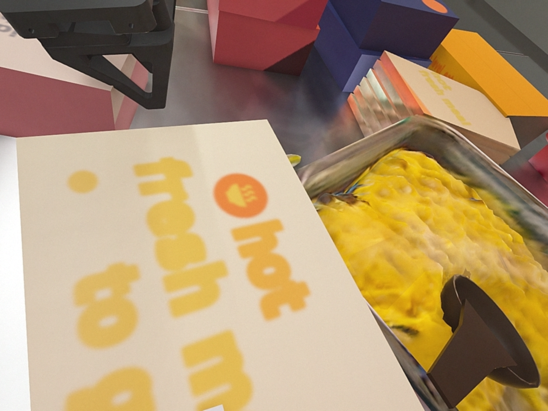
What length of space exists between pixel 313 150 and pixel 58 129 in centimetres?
21.9

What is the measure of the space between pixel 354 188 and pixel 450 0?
0.768 metres

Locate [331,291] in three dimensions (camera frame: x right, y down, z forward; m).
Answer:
(0.022, 0.034, 0.127)

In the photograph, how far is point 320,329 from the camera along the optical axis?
0.384 ft

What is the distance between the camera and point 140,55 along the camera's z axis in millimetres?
178

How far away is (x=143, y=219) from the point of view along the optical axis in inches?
4.79

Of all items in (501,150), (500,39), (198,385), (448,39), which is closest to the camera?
(198,385)

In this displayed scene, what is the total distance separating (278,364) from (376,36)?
14.63 inches

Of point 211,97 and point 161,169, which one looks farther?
point 211,97

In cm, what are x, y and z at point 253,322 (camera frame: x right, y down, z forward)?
(-0.7, 4.0, 11.2)

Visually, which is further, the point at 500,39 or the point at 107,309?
the point at 500,39

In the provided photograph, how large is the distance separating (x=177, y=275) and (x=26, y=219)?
0.176 feet

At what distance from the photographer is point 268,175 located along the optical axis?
0.152m

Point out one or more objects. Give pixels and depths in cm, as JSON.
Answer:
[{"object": "red meal box", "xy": [293, 48], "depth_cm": 36.8}]

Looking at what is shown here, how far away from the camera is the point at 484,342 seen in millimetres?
190

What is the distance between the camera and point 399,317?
0.211 m

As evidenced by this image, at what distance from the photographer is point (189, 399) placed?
0.309 ft

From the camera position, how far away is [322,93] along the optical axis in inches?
15.56
